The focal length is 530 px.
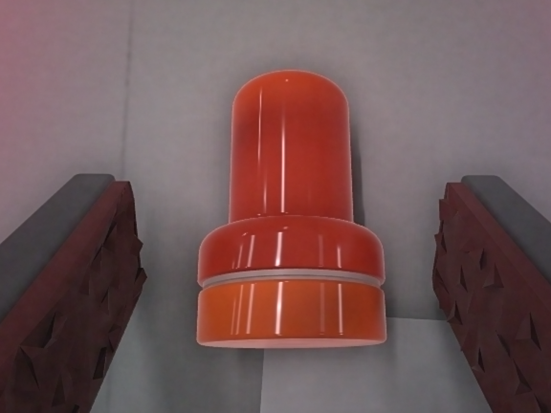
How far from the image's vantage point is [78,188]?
0.217 ft

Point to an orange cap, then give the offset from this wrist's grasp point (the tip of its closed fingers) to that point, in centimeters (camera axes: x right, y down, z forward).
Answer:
[241,311], offset (-0.6, 0.8, -1.2)

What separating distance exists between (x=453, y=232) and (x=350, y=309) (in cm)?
1.6

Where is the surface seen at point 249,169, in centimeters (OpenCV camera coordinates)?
(-0.4, -0.5, 7.2)

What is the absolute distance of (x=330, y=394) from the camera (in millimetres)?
84

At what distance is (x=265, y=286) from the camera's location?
0.062m

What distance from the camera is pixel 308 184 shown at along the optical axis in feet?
0.228

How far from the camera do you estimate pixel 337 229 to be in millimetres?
64

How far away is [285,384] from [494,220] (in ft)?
0.142

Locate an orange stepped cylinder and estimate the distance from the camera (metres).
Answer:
(285, 121), 0.072 metres

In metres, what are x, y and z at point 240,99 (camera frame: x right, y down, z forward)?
(-0.005, -0.015, 0.077)

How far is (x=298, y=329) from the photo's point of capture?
60 mm

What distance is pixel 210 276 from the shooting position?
0.067m

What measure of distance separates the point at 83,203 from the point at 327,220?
2.9cm

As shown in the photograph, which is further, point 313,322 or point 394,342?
point 394,342

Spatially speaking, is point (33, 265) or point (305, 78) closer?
point (33, 265)

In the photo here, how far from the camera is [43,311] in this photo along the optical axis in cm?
4.5

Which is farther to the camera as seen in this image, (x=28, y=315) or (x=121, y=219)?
(x=121, y=219)
